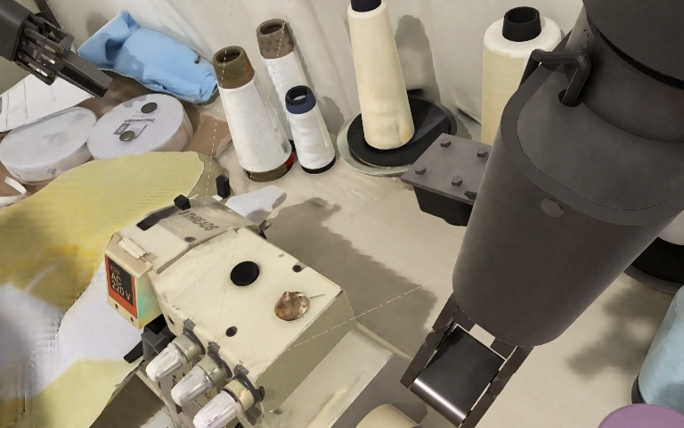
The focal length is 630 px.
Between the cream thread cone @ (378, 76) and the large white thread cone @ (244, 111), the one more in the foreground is the cream thread cone.
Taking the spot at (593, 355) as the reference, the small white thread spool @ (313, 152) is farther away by 9.0 inches.
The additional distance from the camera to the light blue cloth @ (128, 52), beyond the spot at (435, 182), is 34.0 inches.
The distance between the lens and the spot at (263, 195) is 27.1 inches.
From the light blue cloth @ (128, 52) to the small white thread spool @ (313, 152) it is 18.5 inches.
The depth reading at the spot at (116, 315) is 23.8 inches.
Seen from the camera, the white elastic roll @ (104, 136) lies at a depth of 36.8 inches.
